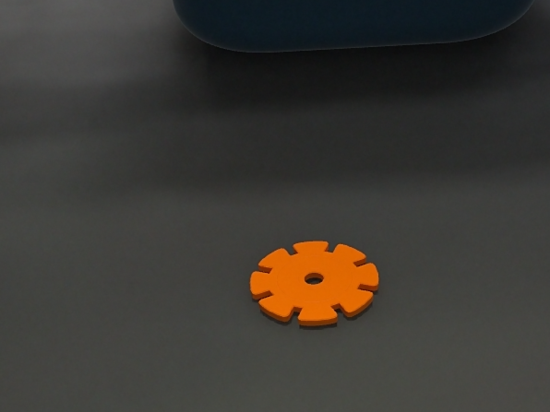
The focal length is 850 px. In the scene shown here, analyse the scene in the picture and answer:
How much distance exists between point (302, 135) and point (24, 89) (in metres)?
0.12

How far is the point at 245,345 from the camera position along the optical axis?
0.646 feet

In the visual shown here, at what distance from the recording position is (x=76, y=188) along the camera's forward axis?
0.863ft

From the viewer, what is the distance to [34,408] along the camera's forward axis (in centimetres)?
18.5

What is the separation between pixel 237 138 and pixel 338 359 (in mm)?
111

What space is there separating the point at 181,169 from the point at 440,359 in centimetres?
11.4

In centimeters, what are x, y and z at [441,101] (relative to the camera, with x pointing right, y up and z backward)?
(5.8, 3.6, -29.4)

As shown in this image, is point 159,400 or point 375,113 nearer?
point 159,400

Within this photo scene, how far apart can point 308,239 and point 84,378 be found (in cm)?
7.2

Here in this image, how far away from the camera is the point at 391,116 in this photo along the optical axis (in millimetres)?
288

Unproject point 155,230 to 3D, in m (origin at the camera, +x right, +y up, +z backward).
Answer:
(-0.034, -0.007, -0.240)

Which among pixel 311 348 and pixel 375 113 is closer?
pixel 311 348

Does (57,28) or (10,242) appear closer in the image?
(10,242)

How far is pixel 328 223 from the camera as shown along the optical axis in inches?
9.31

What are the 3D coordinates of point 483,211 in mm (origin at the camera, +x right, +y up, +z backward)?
(58, -2, -236)

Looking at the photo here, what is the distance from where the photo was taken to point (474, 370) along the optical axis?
18.5 cm

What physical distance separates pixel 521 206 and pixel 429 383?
7.5 cm

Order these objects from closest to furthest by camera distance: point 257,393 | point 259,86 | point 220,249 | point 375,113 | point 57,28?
1. point 257,393
2. point 220,249
3. point 375,113
4. point 259,86
5. point 57,28

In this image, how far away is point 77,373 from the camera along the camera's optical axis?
19.3 centimetres

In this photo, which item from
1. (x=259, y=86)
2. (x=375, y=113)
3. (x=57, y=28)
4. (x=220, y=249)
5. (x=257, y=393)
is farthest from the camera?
(x=57, y=28)

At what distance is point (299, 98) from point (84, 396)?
15.2 centimetres

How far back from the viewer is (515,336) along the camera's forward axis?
0.19 meters

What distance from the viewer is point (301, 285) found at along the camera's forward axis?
0.688 ft
